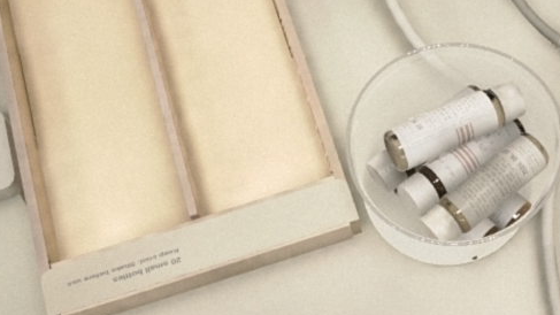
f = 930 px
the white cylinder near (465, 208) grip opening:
2.3cm
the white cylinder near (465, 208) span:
6.3cm
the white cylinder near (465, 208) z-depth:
49.6cm
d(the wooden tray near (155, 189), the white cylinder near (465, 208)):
19.3cm
